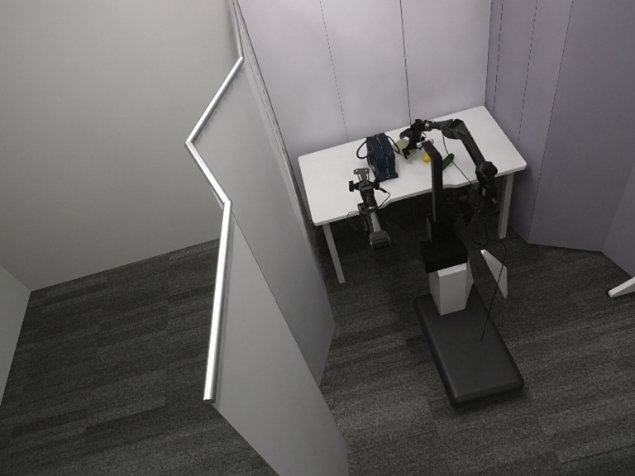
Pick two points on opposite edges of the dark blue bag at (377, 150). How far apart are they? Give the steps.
Physical size ≈ 27.0 cm
Edges: (366, 138), (397, 174)
Size in pixels = √((397 − 366)² + (174 − 138)²) = 48 px
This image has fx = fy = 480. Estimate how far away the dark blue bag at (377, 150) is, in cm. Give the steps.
Depth = focal length × physical size ÷ size in pixels = 480 × 27.0 ÷ 48 = 270.0 cm
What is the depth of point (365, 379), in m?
2.770
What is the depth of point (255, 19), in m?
2.465
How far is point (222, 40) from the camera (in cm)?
265.0
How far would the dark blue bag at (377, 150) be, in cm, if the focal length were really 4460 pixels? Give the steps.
Depth = focal length × physical size ÷ size in pixels = 4460 × 27.0 ÷ 48 = 2508.8 cm
